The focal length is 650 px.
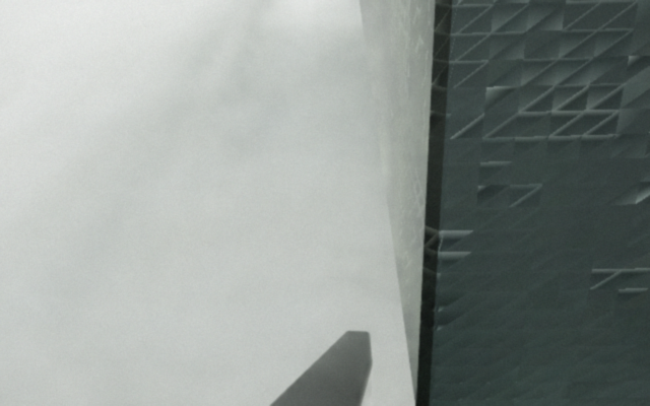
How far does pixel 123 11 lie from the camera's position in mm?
325

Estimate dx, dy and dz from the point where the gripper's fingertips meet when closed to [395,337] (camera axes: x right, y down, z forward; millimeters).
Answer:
(4, 8, 58)

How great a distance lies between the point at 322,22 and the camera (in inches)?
11.92

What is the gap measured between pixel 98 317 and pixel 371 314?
7.5cm

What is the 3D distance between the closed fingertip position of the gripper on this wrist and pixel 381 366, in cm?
5.4

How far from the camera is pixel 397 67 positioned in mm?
87

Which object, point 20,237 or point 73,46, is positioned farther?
point 73,46

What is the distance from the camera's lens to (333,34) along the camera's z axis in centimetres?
29.4

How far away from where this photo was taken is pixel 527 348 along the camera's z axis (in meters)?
0.07

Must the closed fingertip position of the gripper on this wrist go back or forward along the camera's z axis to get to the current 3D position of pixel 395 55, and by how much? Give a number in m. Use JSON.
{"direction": "back", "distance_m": 0.021}

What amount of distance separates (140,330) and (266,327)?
0.112 ft

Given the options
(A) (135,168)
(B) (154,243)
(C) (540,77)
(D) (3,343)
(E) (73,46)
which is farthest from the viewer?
(E) (73,46)

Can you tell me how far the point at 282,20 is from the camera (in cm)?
30.1

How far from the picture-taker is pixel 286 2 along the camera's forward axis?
313 millimetres

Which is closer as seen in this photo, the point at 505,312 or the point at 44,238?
the point at 505,312

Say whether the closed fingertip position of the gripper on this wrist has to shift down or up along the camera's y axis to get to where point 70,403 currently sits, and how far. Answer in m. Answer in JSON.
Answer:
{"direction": "down", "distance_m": 0.022}

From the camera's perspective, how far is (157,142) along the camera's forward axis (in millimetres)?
240

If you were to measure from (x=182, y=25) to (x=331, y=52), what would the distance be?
0.08m

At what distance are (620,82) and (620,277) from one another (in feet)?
0.06

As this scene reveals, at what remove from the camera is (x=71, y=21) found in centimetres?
32.0

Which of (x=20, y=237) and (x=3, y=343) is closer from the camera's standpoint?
(x=3, y=343)

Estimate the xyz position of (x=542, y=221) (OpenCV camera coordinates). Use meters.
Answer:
(0.020, 0.002, 0.060)

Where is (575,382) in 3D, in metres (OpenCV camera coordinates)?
(0.026, 0.019, 0.068)

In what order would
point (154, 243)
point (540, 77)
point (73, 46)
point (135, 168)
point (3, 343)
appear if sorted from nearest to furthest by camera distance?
point (540, 77), point (3, 343), point (154, 243), point (135, 168), point (73, 46)

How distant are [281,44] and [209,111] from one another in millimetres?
57

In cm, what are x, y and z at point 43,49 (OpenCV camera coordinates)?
(-12.9, -7.0, 29.9)

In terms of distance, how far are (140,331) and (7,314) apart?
4.0 cm
